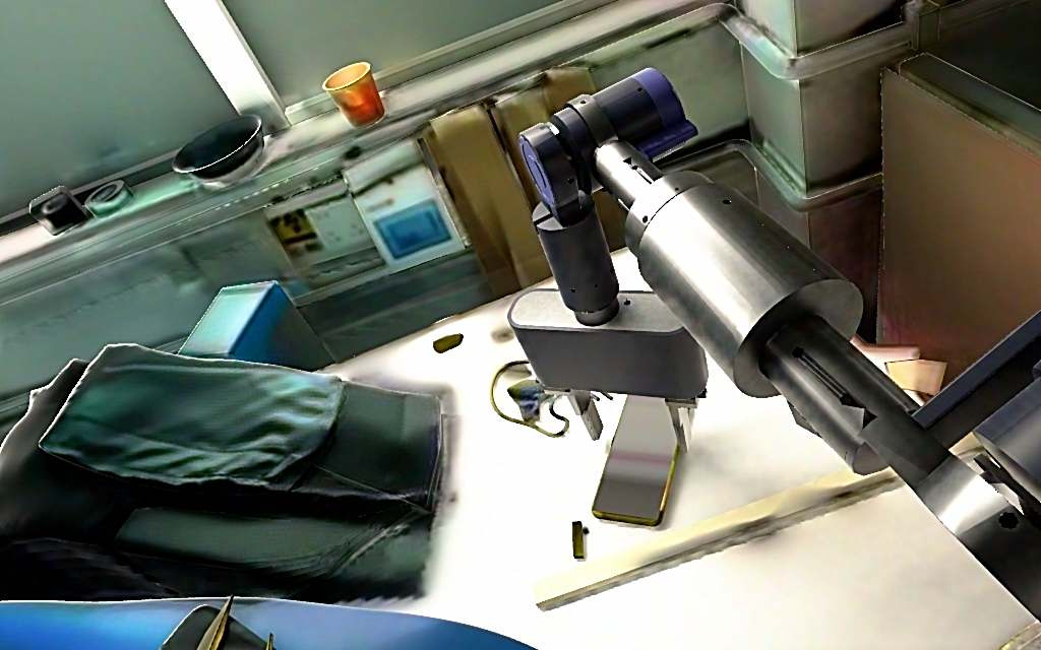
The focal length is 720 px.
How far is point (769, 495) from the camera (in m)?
0.640
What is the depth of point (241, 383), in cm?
80.5
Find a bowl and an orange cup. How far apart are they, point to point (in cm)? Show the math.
Bowl: at (231, 159), depth ≈ 102.7 cm
Orange cup: at (355, 84), depth ≈ 101.9 cm
Gap across the image ≈ 20.7 cm
Depth gap = 102.7 − 101.9 = 0.8 cm
Total distance = √(gap across the image² + depth gap²) = √(20.7² + 0.8²) = 20.7 cm
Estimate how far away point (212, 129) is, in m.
1.124
